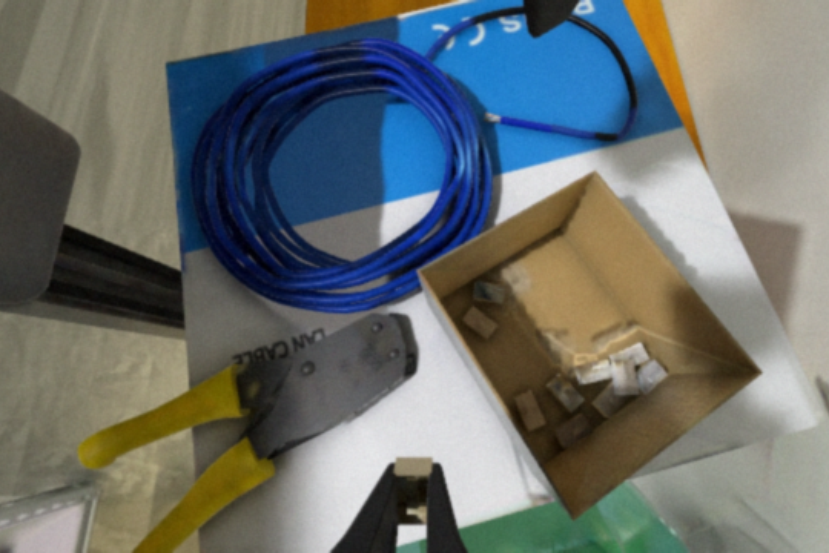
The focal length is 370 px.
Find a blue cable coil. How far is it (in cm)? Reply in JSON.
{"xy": [297, 288], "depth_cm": 24.5}
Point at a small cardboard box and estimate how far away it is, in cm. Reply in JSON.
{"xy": [574, 268], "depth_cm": 26.8}
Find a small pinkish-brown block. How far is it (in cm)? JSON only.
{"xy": [484, 324], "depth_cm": 24.8}
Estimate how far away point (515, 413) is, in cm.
24.1
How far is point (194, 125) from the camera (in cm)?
30.8
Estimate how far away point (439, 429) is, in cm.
24.2
